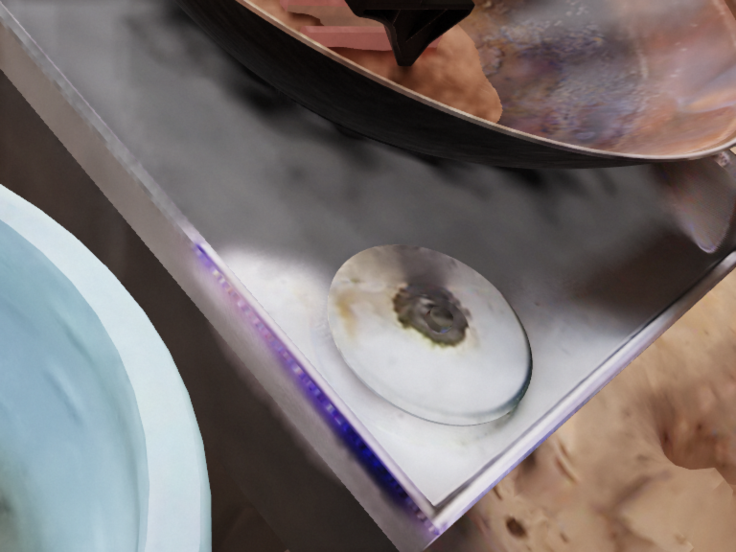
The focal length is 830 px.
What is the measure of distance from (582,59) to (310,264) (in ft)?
1.184

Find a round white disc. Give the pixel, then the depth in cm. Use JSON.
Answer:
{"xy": [459, 355], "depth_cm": 39.6}

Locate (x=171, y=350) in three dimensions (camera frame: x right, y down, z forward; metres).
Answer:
(-0.106, 0.040, 0.443)

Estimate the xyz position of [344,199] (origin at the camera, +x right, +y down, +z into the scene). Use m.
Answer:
(-0.013, -0.042, 0.459)

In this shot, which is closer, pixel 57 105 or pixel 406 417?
pixel 406 417

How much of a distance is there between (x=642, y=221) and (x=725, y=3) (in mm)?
215

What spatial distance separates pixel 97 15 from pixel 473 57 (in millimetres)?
319

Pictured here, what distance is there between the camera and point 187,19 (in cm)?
51.5

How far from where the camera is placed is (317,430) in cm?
36.7

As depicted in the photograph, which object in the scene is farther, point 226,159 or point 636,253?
point 636,253

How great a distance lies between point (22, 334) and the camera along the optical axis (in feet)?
0.777

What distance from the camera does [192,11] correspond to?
0.428 m

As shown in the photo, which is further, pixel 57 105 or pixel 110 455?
pixel 57 105

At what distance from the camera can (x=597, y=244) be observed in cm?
52.0

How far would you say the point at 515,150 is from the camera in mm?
409

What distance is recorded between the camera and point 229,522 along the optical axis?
544 mm

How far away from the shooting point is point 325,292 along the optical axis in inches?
16.12

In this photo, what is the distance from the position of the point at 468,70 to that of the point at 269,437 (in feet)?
1.248
